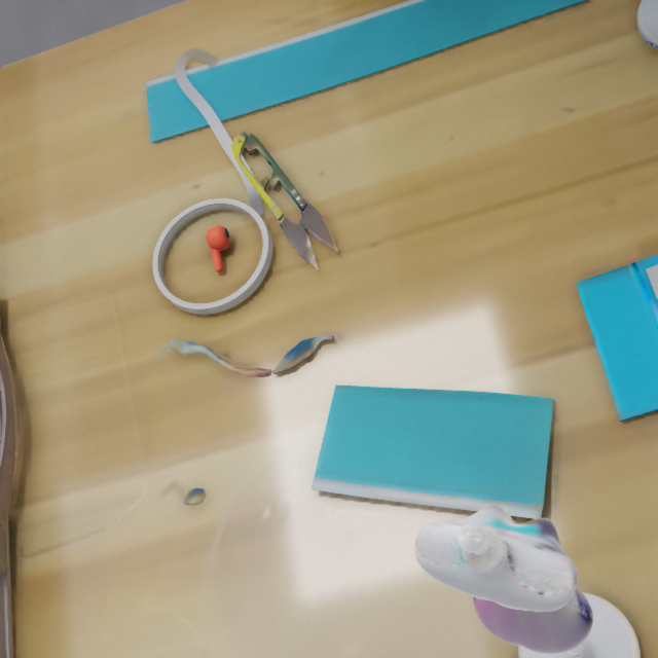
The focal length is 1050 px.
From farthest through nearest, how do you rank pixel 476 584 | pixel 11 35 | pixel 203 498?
1. pixel 11 35
2. pixel 203 498
3. pixel 476 584

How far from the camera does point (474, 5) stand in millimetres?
758

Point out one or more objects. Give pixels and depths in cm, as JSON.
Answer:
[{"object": "white tape roll", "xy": [224, 304], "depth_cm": 70.9}, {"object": "dress form", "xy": [506, 570], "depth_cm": 35.5}, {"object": "coral earbud", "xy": [217, 242], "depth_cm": 72.3}, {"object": "long turquoise strip", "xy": [361, 52], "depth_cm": 77.0}]

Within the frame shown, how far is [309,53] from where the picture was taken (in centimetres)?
78.3

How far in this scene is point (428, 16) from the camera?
766 mm

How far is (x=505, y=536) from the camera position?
1.208 feet

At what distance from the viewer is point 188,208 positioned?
0.75m

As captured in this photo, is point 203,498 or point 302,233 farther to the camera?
point 302,233

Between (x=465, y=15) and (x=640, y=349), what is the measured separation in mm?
287

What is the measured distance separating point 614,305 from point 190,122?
1.135 feet

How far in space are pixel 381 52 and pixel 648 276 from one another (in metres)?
0.26

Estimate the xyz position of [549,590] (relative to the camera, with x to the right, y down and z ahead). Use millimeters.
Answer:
(74, 88, 354)

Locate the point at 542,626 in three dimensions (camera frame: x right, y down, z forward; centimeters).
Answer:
(8.4, 11.7, 41.3)

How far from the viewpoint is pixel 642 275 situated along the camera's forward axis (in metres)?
0.64

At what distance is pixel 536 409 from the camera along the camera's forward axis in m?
0.62

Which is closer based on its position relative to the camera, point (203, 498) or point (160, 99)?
point (203, 498)

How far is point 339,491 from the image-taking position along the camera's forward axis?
63.5 centimetres

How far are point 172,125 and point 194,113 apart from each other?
0.02 m
